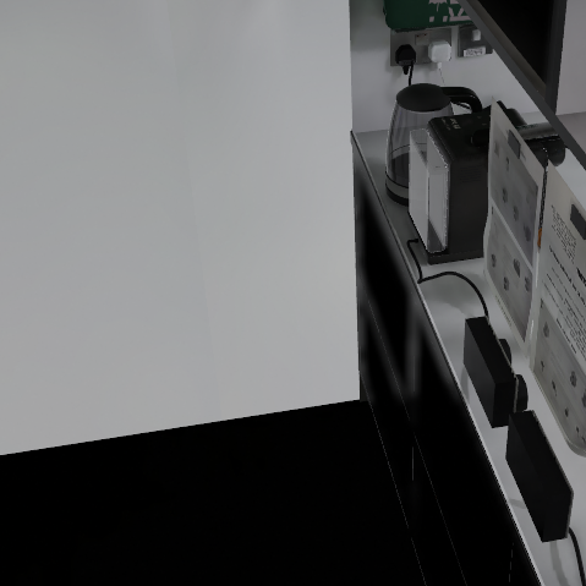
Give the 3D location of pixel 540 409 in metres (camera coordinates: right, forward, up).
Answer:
(0.412, 1.707, -0.194)

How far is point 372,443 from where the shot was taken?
2.904 m

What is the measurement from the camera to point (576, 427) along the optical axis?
3.917ft

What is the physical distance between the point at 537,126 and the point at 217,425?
1.444m

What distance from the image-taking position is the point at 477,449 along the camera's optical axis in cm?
167.4

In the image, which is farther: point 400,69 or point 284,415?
point 284,415

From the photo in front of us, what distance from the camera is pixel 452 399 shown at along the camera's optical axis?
5.987ft

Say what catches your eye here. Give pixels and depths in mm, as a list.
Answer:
- water tank (423, 180): 1972 mm
- paper notice (524, 189): 1256 mm

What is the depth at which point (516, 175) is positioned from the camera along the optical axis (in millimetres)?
1276

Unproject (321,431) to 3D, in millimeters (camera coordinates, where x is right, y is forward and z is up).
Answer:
(81, 2954, -393)

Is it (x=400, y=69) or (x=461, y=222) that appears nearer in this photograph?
(x=461, y=222)

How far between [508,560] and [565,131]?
2.546 ft

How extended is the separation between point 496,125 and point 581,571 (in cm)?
62.7

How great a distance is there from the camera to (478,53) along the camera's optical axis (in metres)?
2.400

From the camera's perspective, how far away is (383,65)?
239.1 cm

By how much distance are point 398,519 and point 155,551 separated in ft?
2.044

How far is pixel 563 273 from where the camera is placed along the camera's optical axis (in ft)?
3.811

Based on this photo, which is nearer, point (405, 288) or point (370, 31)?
point (405, 288)
